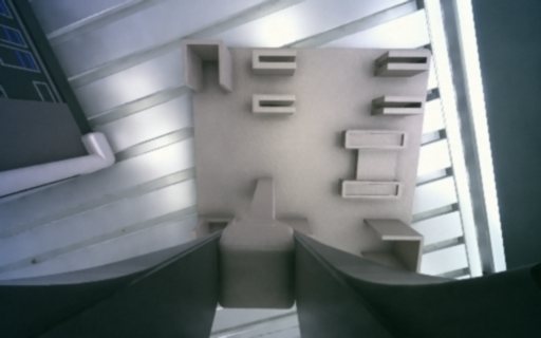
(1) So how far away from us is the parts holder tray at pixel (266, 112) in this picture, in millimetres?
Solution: 184 millimetres
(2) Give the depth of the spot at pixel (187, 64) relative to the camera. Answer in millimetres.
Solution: 167 millimetres
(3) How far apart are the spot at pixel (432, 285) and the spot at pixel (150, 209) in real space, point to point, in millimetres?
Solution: 268 millimetres
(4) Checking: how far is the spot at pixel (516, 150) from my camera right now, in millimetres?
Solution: 990 millimetres
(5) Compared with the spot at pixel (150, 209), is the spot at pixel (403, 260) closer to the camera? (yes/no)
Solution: yes
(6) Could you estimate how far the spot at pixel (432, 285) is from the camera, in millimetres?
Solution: 18 millimetres
